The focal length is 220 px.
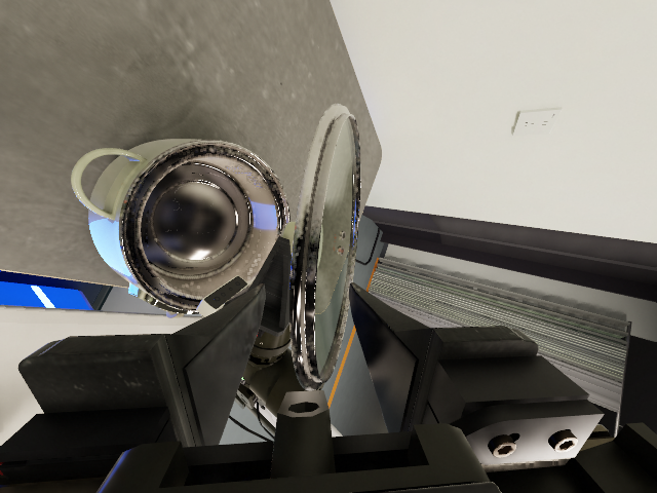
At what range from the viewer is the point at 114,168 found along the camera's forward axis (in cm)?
24.9

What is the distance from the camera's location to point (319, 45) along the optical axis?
0.54 m

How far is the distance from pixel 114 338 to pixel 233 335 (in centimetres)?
4.0

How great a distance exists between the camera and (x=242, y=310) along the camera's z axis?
0.09 meters

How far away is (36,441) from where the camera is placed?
1.80 inches

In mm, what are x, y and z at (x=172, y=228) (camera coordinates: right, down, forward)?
(-233, -27, 324)

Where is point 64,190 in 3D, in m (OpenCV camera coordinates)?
(-0.322, -0.068, 0.263)

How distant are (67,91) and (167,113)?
0.329 ft

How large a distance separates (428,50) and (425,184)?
0.63 m

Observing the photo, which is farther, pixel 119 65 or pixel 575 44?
pixel 575 44

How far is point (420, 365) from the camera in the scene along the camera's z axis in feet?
0.21

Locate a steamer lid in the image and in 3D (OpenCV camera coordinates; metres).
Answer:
(330, 163), at (0.001, -0.042, 0.109)

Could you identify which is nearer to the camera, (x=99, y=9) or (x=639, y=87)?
(x=99, y=9)

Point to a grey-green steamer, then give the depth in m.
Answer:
(148,225), 0.299 m

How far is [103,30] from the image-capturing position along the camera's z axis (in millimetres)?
261

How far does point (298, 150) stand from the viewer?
562 mm

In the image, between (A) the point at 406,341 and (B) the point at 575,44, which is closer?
(A) the point at 406,341

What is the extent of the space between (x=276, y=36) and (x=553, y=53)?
61.4 centimetres

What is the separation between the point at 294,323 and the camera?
102mm
